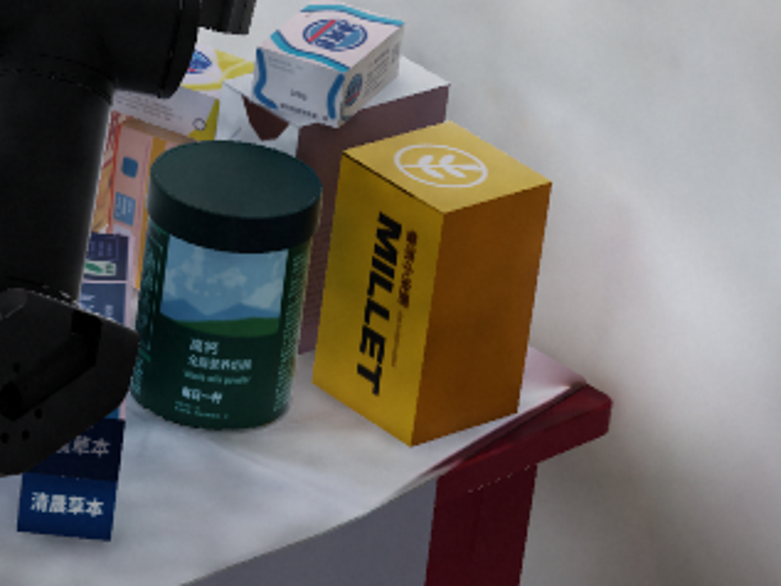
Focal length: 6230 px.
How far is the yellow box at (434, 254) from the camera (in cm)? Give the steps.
True span ≈ 20.1 cm
Edge pixels: (408, 447), (453, 123)
Span in pixels = √((453 - 408)² + (447 - 123)²) = 327 px
Depth = focal length × true span / span in pixels = 6230 × 20.1 / 327 = 382.9 cm
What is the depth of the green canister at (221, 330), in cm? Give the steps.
True span ≈ 9.9 cm
Edge pixels: (135, 320), (297, 339)
Span in pixels = √((297 - 135)² + (339 - 320)²) = 163 px
Depth = focal length × true span / span in pixels = 6230 × 9.9 / 163 = 378.4 cm
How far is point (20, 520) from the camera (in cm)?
363.1
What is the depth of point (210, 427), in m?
3.761
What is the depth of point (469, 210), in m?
3.716
